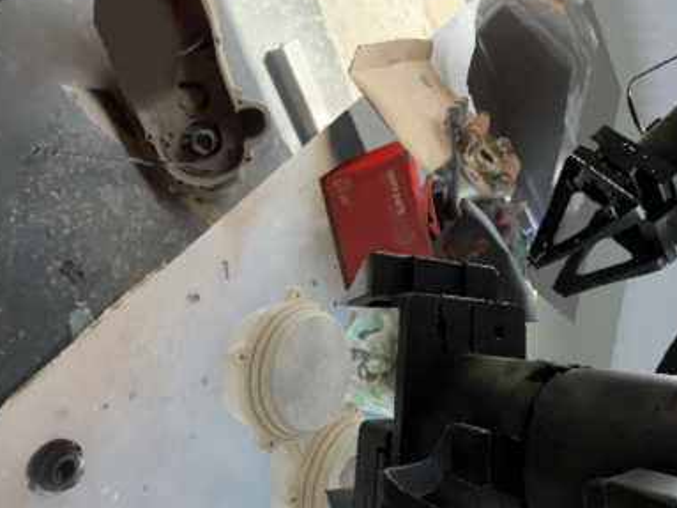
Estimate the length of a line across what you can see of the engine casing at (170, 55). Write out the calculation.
Physical span ≈ 16.7 cm
Edge pixels: (116, 80), (225, 32)
Span in the image = √((225 - 116)² + (80 - 32)²) = 119 px
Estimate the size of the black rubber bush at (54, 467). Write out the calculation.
Physical span ≈ 2.9 cm
Edge pixels: (54, 438), (54, 495)
Span in the image = 495 - 438 = 57 px
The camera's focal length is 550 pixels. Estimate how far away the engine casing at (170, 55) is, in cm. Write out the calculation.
Distance = focal length · physical span / span in the image = 550 · 16.7 / 119 = 77.2 cm
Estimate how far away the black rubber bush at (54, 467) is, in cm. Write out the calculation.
Distance = focal length · physical span / span in the image = 550 · 2.9 / 57 = 28.0 cm
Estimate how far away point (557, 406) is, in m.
0.155
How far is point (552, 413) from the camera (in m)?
0.155
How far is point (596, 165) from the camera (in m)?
0.368
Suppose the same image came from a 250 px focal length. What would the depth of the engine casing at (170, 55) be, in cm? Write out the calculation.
Distance = focal length · physical span / span in the image = 250 · 16.7 / 119 = 35.1 cm
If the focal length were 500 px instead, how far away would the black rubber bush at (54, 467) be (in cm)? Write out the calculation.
Distance = focal length · physical span / span in the image = 500 · 2.9 / 57 = 25.4 cm
